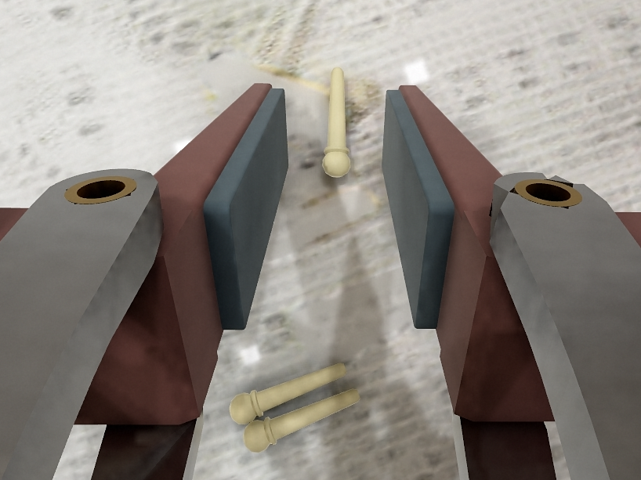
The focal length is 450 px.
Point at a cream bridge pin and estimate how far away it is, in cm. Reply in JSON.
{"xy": [331, 164], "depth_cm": 11.5}
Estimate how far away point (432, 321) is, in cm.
6.1
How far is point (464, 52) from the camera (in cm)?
12.6
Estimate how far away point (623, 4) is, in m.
0.13
